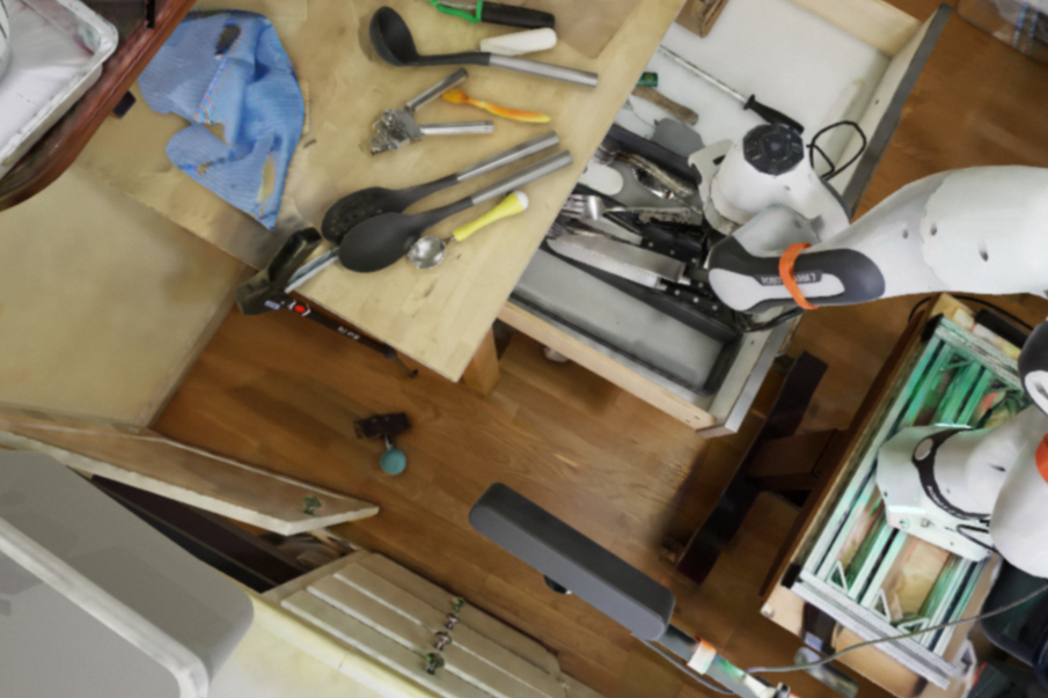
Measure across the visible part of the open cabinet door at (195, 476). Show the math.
Physical span ≈ 58.2 cm
Endpoints: (2, 414), (340, 523)
Span in pixels = sqrt((340 - 2)^2 + (523 - 414)^2) = 355 px
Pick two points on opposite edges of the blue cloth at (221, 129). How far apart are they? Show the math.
Physical span ≈ 22.7 cm
Endpoints: (190, 176), (280, 44)
Span in pixels = sqrt((280 - 190)^2 + (176 - 44)^2) = 160 px
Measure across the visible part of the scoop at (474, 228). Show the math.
Physical span ≈ 18.1 cm
Endpoints: (410, 261), (527, 202)
Span in pixels = sqrt((527 - 410)^2 + (261 - 202)^2) = 131 px
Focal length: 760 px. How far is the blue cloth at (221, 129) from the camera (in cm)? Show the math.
Distance from the camera = focal length * physical span / span in pixels = 760 * 22.7 / 160 = 107.8 cm
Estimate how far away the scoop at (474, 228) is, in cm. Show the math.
Distance from the camera = focal length * physical span / span in pixels = 760 * 18.1 / 131 = 105.0 cm
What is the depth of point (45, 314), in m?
1.308
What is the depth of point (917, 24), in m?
1.291
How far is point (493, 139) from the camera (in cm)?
109.5
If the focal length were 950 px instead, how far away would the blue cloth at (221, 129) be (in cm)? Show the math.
Distance from the camera = focal length * physical span / span in pixels = 950 * 22.7 / 160 = 134.8 cm
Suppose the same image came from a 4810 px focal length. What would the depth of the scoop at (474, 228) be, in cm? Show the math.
Distance from the camera = focal length * physical span / span in pixels = 4810 * 18.1 / 131 = 664.6 cm
